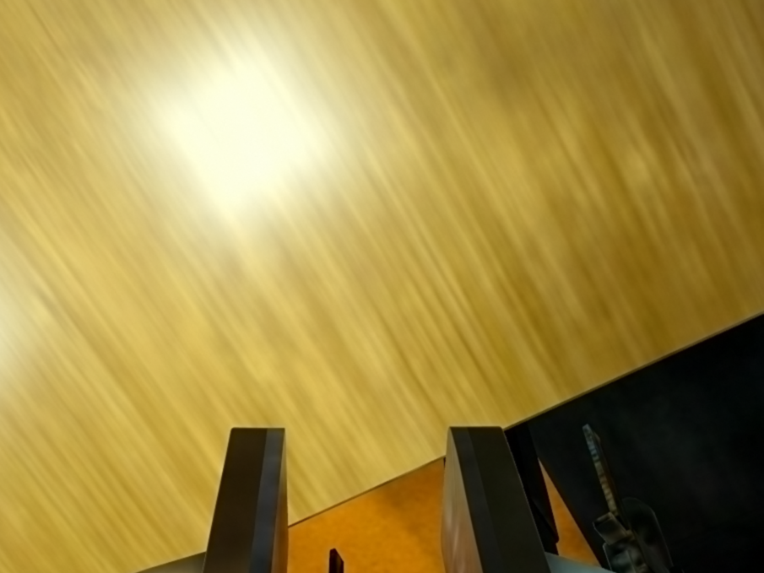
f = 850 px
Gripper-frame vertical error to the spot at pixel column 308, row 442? 12.1 cm down
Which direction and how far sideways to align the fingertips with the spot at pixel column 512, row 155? 6.0 cm to the right
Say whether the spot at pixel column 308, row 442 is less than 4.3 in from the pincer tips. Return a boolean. false
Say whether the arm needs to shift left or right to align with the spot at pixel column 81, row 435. left
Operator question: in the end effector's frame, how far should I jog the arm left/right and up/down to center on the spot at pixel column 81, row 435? 11.1 cm to the left / 12.3 cm down
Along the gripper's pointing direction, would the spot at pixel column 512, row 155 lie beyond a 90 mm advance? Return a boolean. true
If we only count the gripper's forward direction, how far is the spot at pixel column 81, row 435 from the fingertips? approx. 20.6 cm
